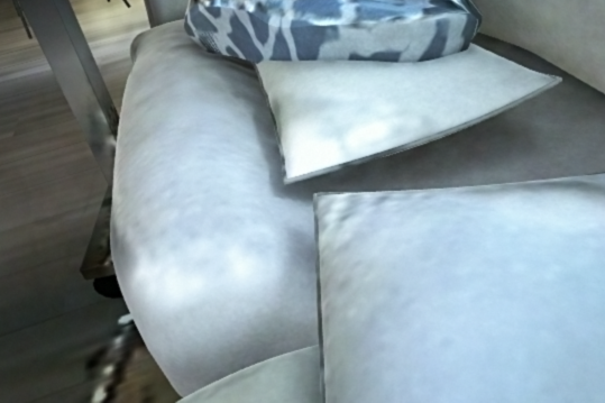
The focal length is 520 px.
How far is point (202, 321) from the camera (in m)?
0.52
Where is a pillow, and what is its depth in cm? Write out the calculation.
Location: (381, 122)
Edge pixels: (272, 122), (508, 60)
Apparent size = sqrt((508 - 272)^2 + (122 - 60)^2) = 244 px
True size ≈ 31.4 cm
Depth = focal length * true size / apparent size = 520 * 31.4 / 244 = 66.9 cm
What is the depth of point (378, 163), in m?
0.72
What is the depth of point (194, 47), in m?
0.97
